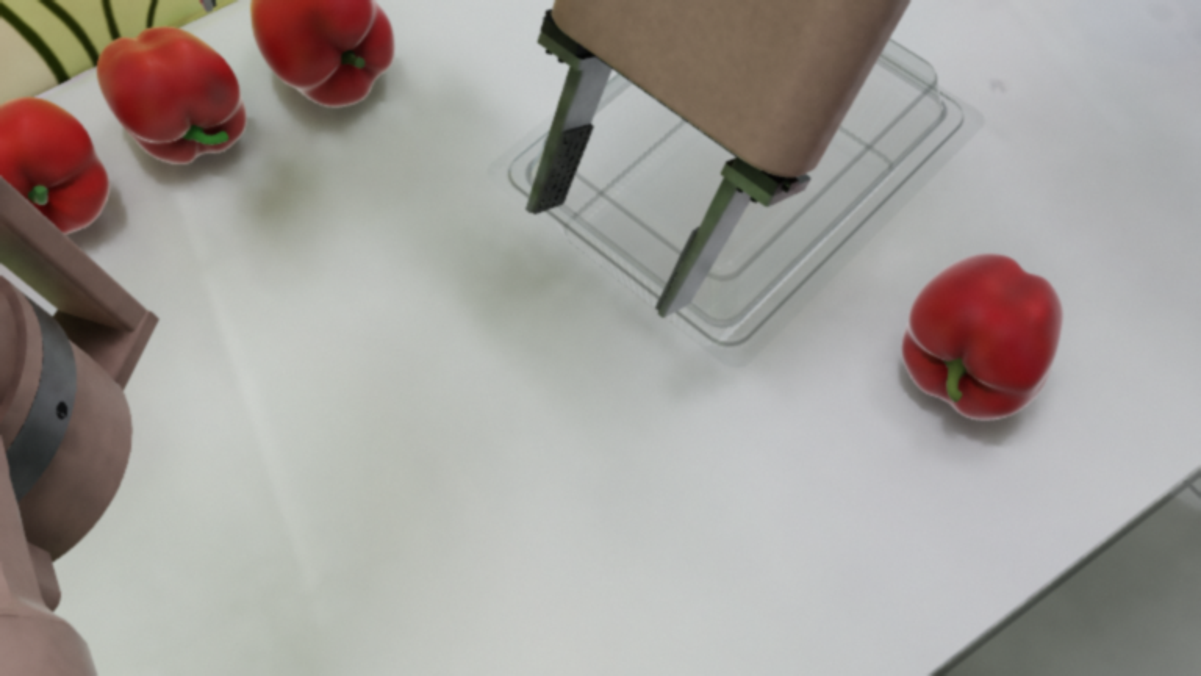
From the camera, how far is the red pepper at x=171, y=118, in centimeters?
66.7 cm.

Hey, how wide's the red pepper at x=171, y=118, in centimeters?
7.1 cm.

